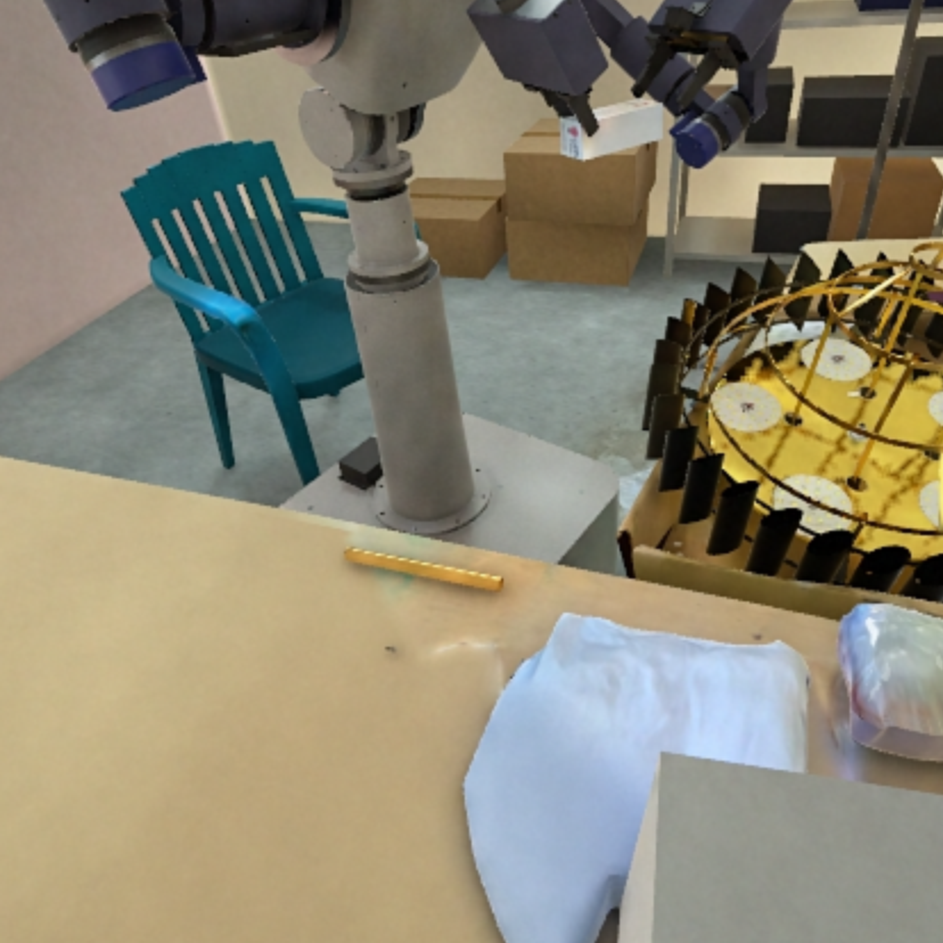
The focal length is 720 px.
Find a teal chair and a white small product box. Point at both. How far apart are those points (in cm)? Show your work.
Teal chair: pixel (292, 356), depth ≈ 177.5 cm
White small product box: pixel (632, 128), depth ≈ 84.4 cm
Difference in the image plane ≈ 66.9 cm
Depth difference = 177.5 - 84.4 = 93.1 cm
Distance = √(difference in the image plane² + depth difference²) = √(66.9² + 93.1²) = 114.6 cm
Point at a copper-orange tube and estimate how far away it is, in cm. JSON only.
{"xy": [429, 570], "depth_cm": 63.8}
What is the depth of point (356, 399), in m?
2.404
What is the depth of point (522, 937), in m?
0.402
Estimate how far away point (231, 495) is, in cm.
206.0
